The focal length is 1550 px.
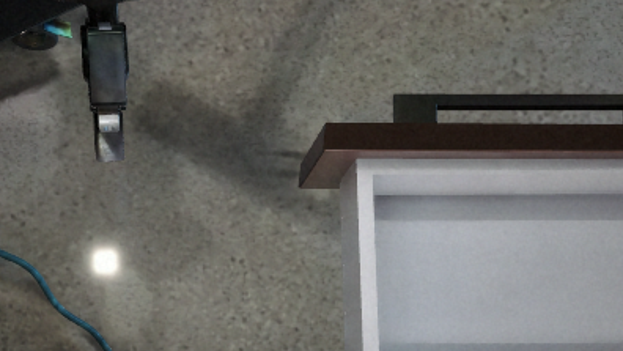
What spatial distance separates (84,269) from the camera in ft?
6.343

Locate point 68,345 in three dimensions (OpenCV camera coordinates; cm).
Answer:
(-30.2, 21.1, 191.2)

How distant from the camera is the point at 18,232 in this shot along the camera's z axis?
193.3 cm

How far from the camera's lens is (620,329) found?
4.189ft

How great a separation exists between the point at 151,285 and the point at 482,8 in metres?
0.573

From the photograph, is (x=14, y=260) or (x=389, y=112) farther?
(x=389, y=112)

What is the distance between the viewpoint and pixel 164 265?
6.388 ft

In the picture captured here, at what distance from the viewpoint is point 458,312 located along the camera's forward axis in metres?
1.263

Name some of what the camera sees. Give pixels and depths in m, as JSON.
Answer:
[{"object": "teal cord", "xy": [2, 254], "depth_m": 1.768}]

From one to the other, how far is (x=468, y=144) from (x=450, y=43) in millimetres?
894

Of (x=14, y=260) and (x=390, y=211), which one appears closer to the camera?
(x=390, y=211)

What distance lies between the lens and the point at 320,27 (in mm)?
2036

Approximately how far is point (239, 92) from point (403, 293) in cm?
79.0

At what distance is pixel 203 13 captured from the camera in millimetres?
2020

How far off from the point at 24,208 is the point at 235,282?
11.12 inches

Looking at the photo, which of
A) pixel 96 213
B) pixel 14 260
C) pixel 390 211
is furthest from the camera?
pixel 96 213

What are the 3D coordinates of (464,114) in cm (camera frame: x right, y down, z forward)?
(20.1, -8.0, 203.6)

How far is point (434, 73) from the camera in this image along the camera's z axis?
80.40 inches
